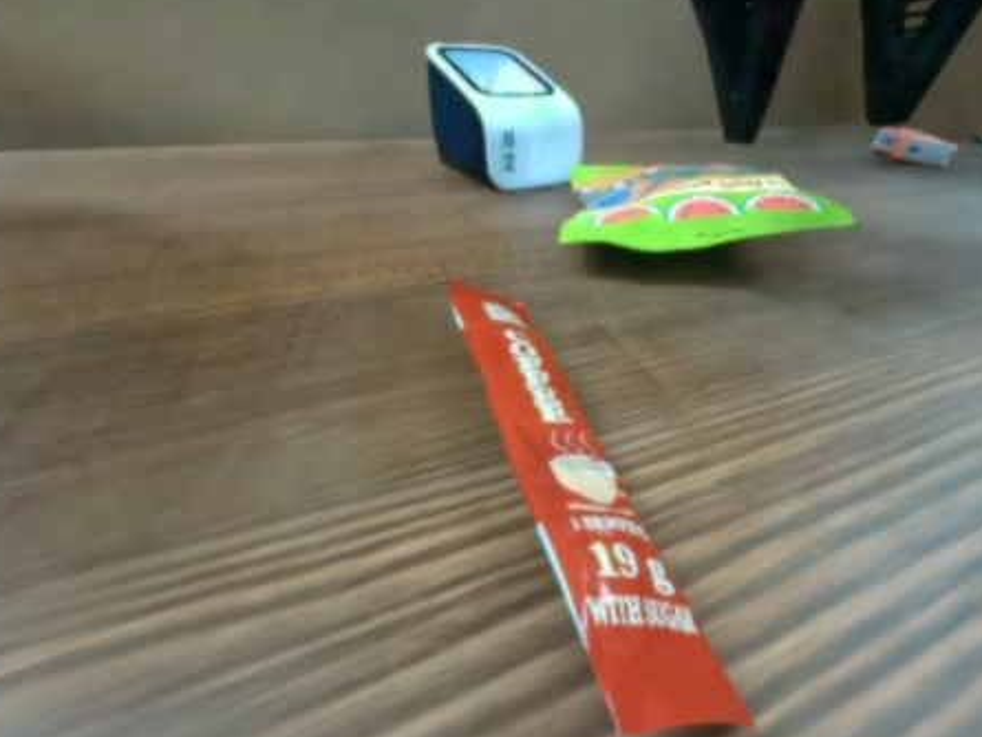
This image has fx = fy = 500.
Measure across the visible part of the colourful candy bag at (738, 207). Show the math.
Physical size: about 14.6 cm
Edge pixels: (585, 207), (840, 207)
Size in pixels = 840 - 585 = 255 px
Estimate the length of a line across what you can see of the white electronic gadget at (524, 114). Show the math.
Physical size: about 11.9 cm
Edge pixels: (430, 119), (577, 112)
Size in pixels = sqrt((577 - 430)^2 + (119 - 112)^2) = 147 px
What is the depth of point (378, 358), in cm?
18.0
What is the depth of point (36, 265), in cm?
23.3
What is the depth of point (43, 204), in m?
0.31
